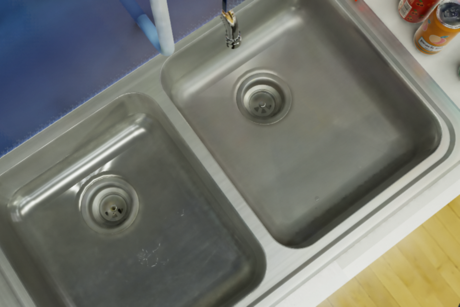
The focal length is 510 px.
The straight-line distance between the gripper tips and the spot at column 10, row 91 is 182 mm.
Along where the gripper points, the separation between its tips and the spot at column 17, row 96 is 146 mm.
Laterally, the spot at column 159, row 37 lies away from the gripper tips by 28 mm left.
To line the gripper up with the spot at column 17, row 96, it needs to move 100 mm left.
Counting only the direction the gripper points, the spot at column 159, row 37 is ahead of the jaw tips by 147 mm.
